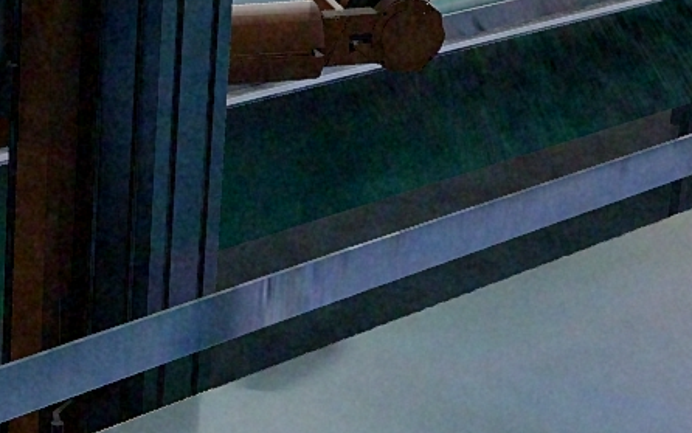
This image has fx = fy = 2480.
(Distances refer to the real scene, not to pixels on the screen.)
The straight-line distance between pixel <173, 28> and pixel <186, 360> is 0.27 metres.
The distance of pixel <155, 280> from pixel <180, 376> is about 0.09 metres.
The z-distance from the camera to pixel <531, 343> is 1.92 metres.
